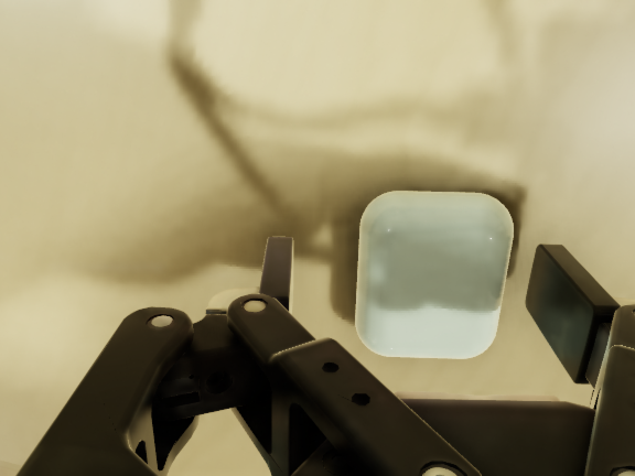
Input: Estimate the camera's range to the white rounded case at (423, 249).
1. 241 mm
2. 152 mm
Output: 2
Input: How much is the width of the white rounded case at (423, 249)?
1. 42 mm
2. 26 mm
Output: 1
